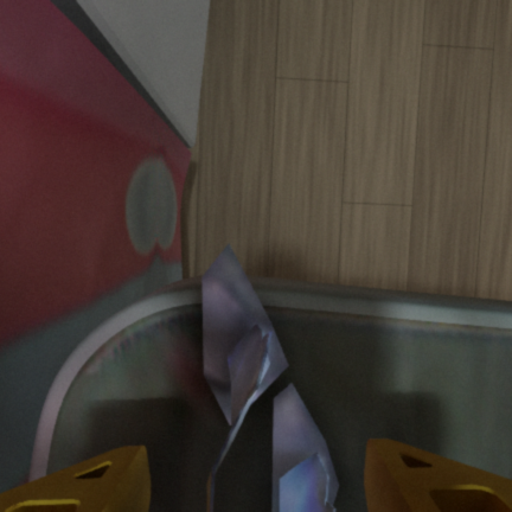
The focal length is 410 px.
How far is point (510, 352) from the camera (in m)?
0.125
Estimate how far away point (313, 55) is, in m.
0.839
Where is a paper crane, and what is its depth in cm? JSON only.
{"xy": [295, 433], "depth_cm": 12.2}
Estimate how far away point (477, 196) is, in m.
0.873
